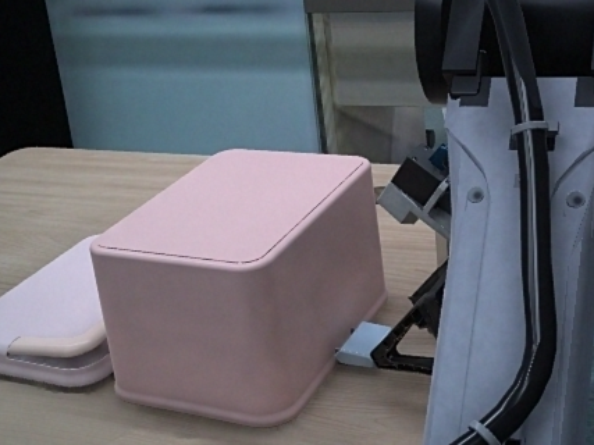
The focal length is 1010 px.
Comparing how far the spot at (205,227) and the spot at (315,54) are from the camera, the farther is the spot at (315,54).
From the viewpoint of this photo, the spot at (56,262) is 937 mm away.
The depth of the spot at (497,398) is 314 mm.
In camera coordinates, the spot at (500,99) has a depth of 345 mm.
The depth of the spot at (205,276) is 676 mm.
From the lens, the spot at (322,131) is about 2273 mm away.
The vector from the spot at (56,262) to the spot at (497,398) has a length of 686 mm.
